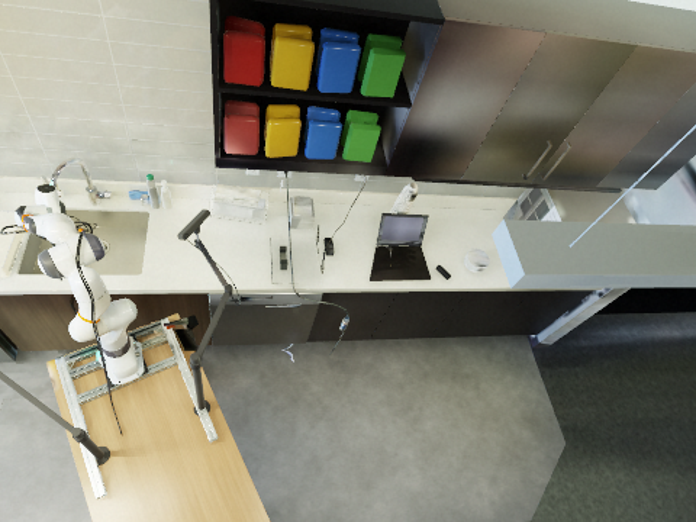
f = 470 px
- Check which of the spot at pixel (145, 445) and the clear holder at (235, 197) is farther from the camera.
- I think the clear holder at (235, 197).
- What's the spatial distance between the laptop at (406, 235) and the spot at pixel (145, 445)? Round it.
- Close to 168 cm.
- Looking at this photo, what's the depth of the spot at pixel (89, 416)? Round it.
- 203 cm, roughly.
